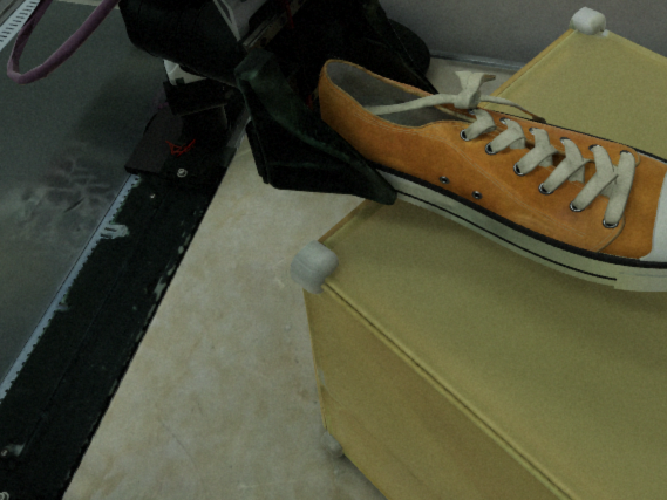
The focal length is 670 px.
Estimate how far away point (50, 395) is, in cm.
74.9
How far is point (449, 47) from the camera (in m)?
1.18
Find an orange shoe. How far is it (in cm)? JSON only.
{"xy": [578, 186], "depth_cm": 35.3}
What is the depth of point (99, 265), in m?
0.86
